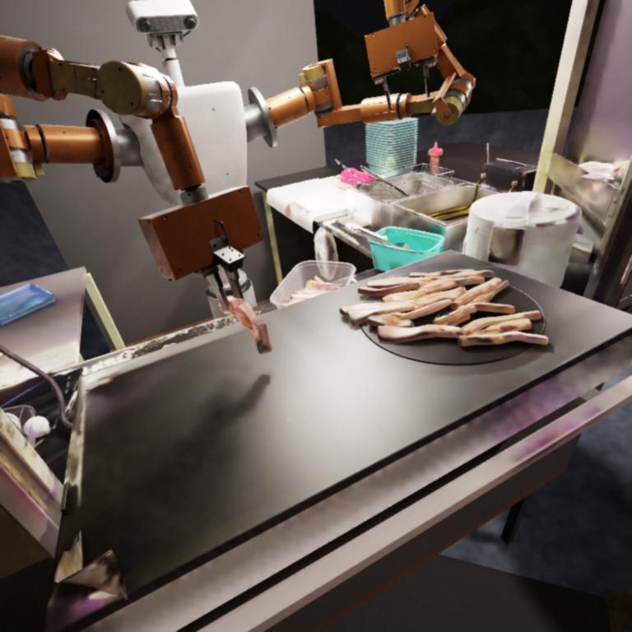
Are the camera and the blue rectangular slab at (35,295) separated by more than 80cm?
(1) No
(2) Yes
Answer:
(2) Yes
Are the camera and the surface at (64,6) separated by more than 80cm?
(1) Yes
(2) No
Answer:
(1) Yes
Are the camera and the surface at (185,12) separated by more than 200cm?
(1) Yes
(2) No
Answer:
(2) No
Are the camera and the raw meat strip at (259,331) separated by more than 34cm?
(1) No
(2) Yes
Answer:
(2) Yes
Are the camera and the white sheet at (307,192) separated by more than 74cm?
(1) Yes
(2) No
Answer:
(1) Yes
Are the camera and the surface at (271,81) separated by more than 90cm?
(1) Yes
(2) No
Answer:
(1) Yes
